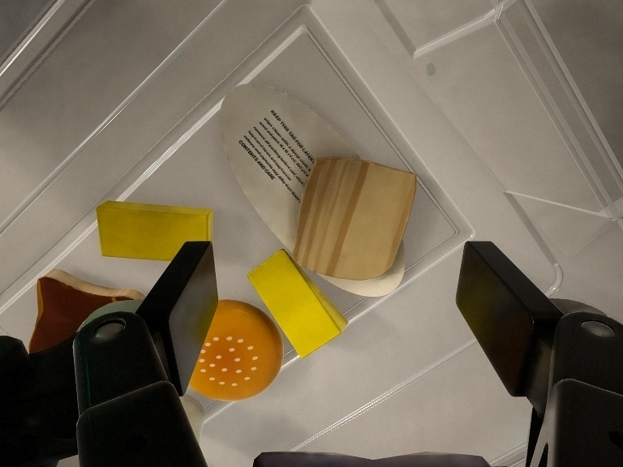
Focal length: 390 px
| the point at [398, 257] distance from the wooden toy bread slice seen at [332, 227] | 46 millimeters |
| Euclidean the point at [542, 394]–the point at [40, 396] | 90 millimeters |
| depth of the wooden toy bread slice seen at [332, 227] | 216 millimeters |
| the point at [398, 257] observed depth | 232 millimeters |
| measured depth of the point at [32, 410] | 63 millimeters |
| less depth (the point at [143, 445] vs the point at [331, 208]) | the point at [143, 445] |
